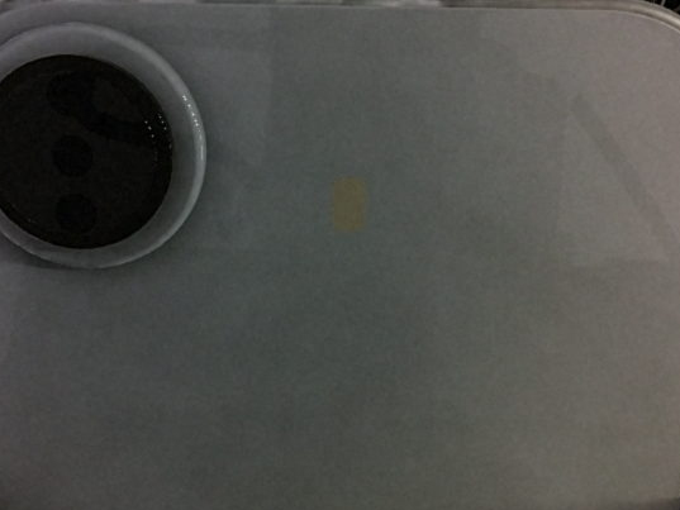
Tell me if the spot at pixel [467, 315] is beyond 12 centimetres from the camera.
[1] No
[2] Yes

1

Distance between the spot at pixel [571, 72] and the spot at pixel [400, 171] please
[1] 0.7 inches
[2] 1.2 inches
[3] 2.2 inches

1

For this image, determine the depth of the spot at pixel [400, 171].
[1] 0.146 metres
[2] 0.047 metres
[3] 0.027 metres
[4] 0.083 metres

4

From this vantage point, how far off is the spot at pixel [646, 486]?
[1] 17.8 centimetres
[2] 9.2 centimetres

2

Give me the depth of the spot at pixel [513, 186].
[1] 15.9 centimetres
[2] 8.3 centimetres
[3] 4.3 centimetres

2

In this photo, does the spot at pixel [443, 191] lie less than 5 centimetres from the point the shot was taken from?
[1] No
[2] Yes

1

